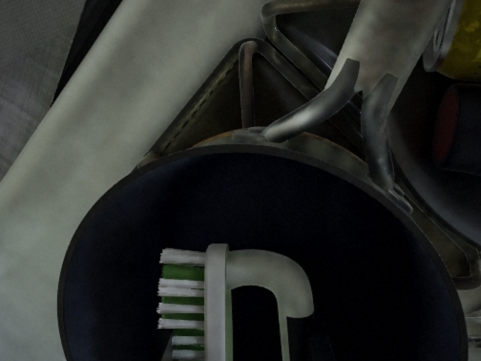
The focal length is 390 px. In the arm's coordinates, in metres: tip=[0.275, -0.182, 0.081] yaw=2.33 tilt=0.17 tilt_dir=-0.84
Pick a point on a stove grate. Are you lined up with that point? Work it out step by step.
Stove grate: pixel (217, 74)
Spot straight below the gripper: (266, 271)
Error right in the picture ≈ -0.040 m
Error up in the picture ≈ 0.118 m
Picture right, in the arm's axes = (cos(yaw), sin(yaw)) = (cos(2.33), sin(2.33)) = (-0.688, 0.725)
Picture up, in the arm's axes = (-sin(yaw), cos(yaw)) = (-0.725, -0.688)
Move = error right × picture right + error up × picture up = -0.040 × (-0.688, 0.725) + 0.118 × (-0.725, -0.688) = (-0.058, -0.110) m
Target = tip + move = (0.275, -0.182) + (-0.058, -0.110) = (0.217, -0.292) m
Distance to move = √((-0.058)² + (-0.110)²) = 0.124 m
Lined up (within 0.02 m)? 0.124 ≥ 0.02, so no
